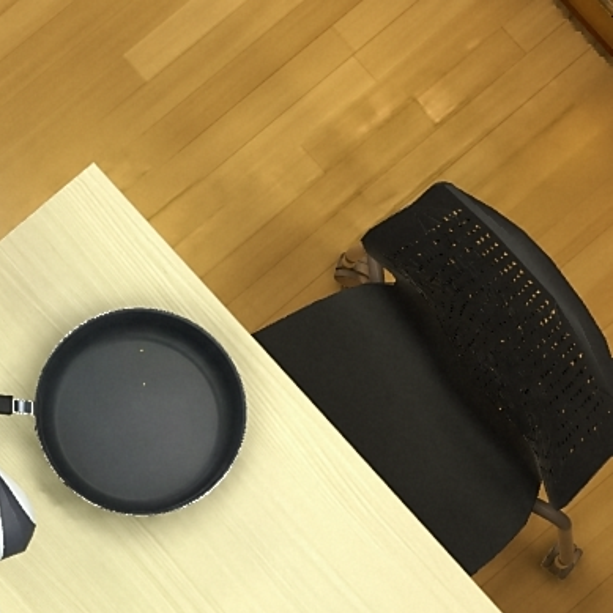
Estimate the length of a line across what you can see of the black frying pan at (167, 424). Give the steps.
Actual span ≈ 26.1 cm
Edge pixels: (66, 334), (152, 514)
Apparent span = √((152 - 66)² + (514 - 334)²) = 199 px
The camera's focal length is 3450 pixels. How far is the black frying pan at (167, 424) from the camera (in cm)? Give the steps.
Distance = focal length × actual span / apparent span = 3450 × 26.1 / 199 = 452.5 cm
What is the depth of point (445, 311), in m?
4.730
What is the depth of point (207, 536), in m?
4.528
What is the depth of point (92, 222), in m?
4.603
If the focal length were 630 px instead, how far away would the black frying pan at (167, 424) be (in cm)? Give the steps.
Distance = focal length × actual span / apparent span = 630 × 26.1 / 199 = 82.6 cm
